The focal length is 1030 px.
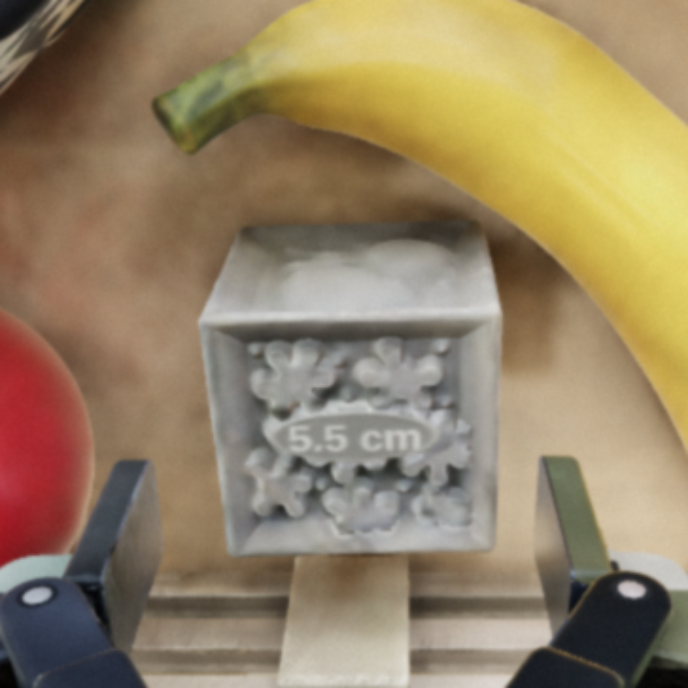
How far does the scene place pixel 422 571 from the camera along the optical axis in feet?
0.902

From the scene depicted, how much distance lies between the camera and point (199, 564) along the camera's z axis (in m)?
0.277

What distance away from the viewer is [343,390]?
0.197 m

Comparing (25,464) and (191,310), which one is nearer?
(25,464)

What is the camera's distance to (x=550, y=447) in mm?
257

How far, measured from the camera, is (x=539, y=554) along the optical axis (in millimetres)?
186

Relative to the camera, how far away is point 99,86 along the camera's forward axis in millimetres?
226

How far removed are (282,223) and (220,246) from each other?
0.051 feet

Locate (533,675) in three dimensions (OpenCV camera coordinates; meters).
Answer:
(0.023, 0.041, 0.124)

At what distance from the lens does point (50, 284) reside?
24.5cm

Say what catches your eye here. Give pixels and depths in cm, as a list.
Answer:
- grey block (380, 430): 19.7 cm

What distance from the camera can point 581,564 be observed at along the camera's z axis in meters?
0.154

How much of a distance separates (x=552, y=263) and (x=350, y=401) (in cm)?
6.8

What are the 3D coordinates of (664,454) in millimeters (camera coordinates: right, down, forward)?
(81, 28, 256)

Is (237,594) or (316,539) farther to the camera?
(237,594)

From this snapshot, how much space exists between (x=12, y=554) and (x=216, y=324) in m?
0.059

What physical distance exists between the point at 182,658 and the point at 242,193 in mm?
114

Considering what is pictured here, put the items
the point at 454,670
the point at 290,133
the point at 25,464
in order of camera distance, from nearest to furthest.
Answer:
the point at 25,464 < the point at 290,133 < the point at 454,670
